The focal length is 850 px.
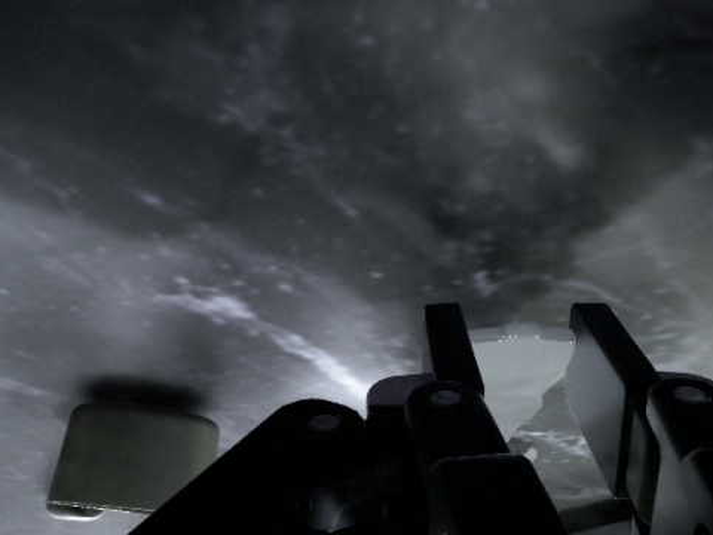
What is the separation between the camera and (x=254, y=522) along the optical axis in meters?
0.101

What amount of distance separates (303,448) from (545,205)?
2.59 inches

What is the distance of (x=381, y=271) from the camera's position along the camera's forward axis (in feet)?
0.566

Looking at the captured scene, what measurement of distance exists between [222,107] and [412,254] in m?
0.055

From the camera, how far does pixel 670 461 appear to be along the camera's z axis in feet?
0.379

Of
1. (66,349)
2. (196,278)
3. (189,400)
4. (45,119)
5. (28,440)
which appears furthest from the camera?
(28,440)

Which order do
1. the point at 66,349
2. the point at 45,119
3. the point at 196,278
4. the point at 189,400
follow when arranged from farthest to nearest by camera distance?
1. the point at 189,400
2. the point at 66,349
3. the point at 196,278
4. the point at 45,119

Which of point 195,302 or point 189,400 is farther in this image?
point 189,400

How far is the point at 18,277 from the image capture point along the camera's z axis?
0.567ft

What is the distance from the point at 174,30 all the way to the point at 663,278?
4.51 inches

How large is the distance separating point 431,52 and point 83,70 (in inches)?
1.92

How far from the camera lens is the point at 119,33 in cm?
11.4

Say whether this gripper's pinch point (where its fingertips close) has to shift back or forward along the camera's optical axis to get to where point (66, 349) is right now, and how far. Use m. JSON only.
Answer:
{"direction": "forward", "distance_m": 0.032}

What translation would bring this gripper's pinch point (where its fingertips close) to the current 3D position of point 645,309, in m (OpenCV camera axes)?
(0.034, -0.007, 0.017)

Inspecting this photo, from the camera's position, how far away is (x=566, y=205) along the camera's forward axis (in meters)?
0.152

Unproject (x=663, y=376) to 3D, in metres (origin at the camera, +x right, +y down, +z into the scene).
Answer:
(0.053, 0.019, 0.144)

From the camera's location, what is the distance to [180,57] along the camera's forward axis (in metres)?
0.118

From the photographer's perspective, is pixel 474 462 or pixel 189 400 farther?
pixel 189 400

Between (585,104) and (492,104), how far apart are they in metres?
0.014

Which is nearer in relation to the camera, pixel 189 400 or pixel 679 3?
pixel 679 3

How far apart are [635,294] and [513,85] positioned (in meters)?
0.078

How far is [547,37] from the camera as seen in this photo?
0.377 ft

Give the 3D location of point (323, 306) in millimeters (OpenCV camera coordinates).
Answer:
(-7, 9, 187)

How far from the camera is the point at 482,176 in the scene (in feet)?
0.470

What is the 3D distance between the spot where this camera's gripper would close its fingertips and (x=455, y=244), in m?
0.026

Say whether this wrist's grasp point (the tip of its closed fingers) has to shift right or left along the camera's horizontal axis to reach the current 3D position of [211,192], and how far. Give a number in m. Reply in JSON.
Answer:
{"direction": "left", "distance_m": 0.056}

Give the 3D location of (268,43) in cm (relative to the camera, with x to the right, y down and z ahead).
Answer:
(-1.2, -3.0, 11.5)
